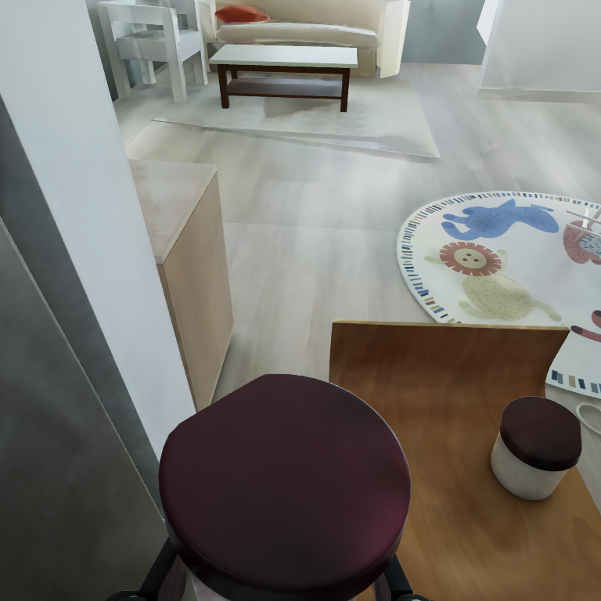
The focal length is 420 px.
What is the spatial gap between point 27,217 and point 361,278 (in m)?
1.525

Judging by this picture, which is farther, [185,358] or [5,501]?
[185,358]

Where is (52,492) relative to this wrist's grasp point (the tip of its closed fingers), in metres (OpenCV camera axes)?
(-0.236, 0.082, 0.230)

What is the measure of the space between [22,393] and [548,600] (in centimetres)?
58.8

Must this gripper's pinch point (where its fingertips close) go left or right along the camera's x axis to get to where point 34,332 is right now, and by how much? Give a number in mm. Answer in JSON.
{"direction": "left", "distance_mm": 239}

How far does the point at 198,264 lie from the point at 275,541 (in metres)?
1.004

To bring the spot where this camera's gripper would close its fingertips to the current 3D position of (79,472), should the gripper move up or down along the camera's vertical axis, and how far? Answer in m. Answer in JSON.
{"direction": "down", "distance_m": 0.083}

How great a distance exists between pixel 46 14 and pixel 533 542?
30.95 inches

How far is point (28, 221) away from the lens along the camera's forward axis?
0.446 meters

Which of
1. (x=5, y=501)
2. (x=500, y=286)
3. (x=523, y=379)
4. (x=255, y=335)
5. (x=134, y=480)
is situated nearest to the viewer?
(x=5, y=501)

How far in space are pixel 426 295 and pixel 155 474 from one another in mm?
1302

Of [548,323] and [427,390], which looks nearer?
[427,390]

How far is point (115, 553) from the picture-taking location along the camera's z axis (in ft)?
1.840

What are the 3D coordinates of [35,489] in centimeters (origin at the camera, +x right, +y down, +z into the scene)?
(-24.5, 17.5, 39.1)

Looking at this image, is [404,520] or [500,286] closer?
[404,520]

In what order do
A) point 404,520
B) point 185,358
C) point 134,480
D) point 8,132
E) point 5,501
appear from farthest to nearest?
point 185,358 > point 134,480 > point 8,132 > point 5,501 > point 404,520

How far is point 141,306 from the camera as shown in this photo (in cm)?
65.8

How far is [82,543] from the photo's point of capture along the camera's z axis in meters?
0.474

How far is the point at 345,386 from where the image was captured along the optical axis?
0.680 metres

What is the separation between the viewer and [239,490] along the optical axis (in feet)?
0.500

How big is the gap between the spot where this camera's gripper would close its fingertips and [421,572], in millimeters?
395

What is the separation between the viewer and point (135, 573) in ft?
2.078

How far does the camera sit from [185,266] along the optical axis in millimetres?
992

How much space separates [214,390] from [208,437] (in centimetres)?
126.1

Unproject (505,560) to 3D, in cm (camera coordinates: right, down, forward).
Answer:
(24.3, 30.9, 50.1)

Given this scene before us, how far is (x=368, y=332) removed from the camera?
0.633 metres

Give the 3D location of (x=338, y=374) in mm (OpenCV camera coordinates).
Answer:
(61, 120, 682)
